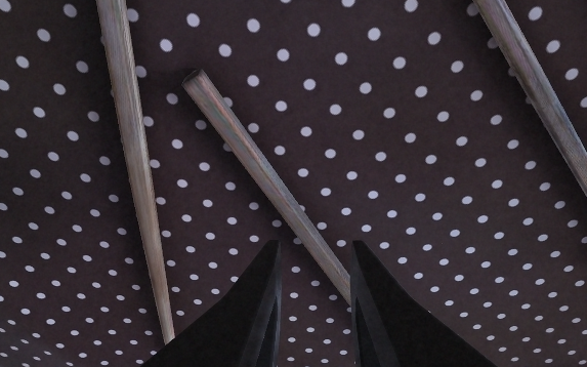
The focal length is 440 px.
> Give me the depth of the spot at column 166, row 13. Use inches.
Approximately 5.0 inches
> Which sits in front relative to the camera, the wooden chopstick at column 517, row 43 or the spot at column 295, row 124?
The wooden chopstick at column 517, row 43
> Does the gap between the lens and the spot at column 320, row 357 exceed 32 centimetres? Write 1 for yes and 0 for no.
0
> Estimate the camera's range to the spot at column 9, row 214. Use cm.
Approximately 17.1 centimetres
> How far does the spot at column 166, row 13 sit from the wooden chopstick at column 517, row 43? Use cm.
Approximately 9.9 centimetres
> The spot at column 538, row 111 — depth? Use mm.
Approximately 133 millimetres
